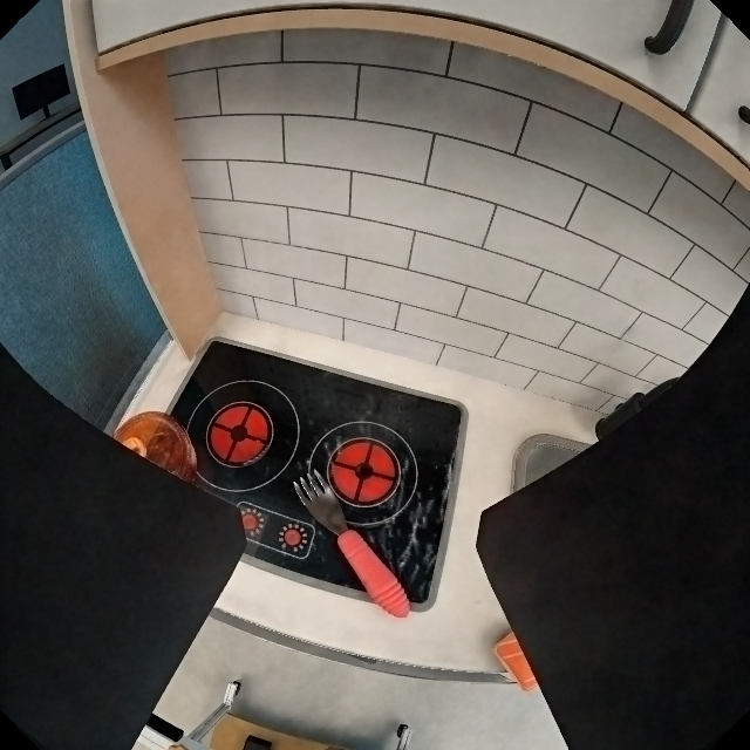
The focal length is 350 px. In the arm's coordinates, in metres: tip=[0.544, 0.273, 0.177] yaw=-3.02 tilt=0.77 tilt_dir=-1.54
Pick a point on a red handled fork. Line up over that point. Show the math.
Red handled fork: at (326, 506)
Spot straight below the gripper: (346, 561)
Gap right in the picture ≈ -0.017 m
Gap up in the picture ≈ 0.043 m
Picture right, in the arm's axes = (cos(yaw), sin(yaw)) = (cos(-3.02), sin(-3.02)) = (-0.993, -0.121)
Picture up, in the arm's axes = (-sin(yaw), cos(yaw)) = (0.121, -0.993)
Move = gap right × picture right + gap up × picture up = -0.017 × (-0.993, -0.121) + 0.043 × (0.121, -0.993) = (0.022, -0.041) m
Goal = tip + move = (0.544, 0.273) + (0.022, -0.041) = (0.566, 0.232) m
Length of the move = √(0.022² + (-0.041)²) = 0.047 m
Lined up before moving (within 0.02 m)? 0.047 ≥ 0.02, so no
